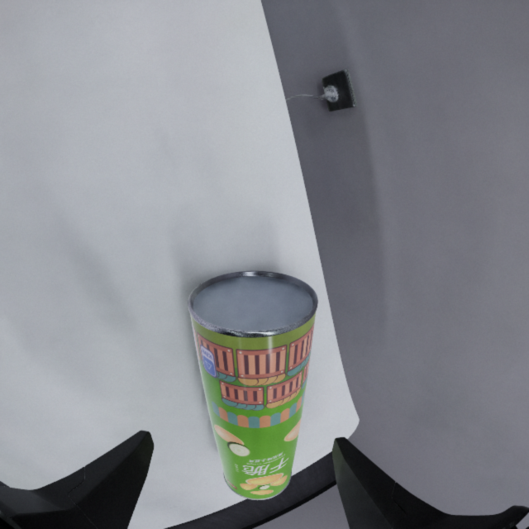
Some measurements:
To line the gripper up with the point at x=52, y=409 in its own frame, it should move 0.15 m left and 0.04 m down.
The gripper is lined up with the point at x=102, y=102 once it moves 0.07 m left and 0.16 m up.
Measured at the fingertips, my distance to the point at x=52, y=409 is 0.16 m.
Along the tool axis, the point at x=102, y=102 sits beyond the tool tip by 0.03 m.
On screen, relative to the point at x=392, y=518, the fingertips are higher.
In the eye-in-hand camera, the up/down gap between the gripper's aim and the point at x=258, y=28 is 0.22 m up.
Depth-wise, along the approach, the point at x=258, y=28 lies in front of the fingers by 0.06 m.
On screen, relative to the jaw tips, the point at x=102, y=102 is higher.
